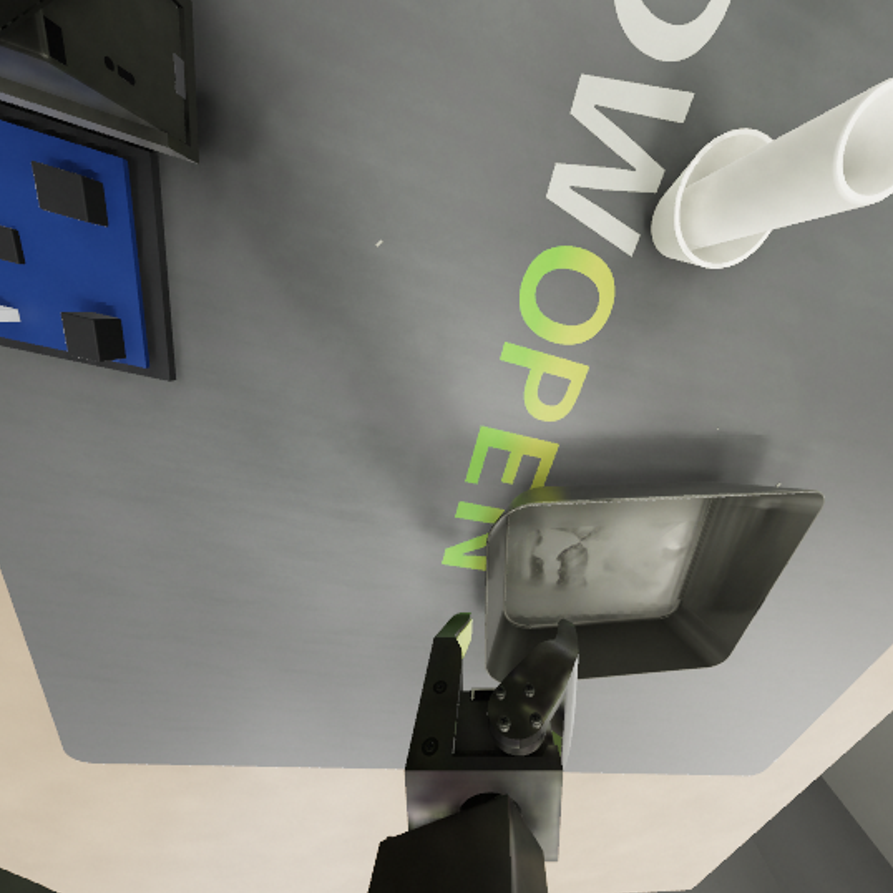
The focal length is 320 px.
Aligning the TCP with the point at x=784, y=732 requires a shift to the right.
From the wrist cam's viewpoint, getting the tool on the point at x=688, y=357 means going up.
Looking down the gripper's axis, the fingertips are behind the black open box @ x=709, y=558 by thirty-nine millimetres.
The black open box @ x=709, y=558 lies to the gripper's right.
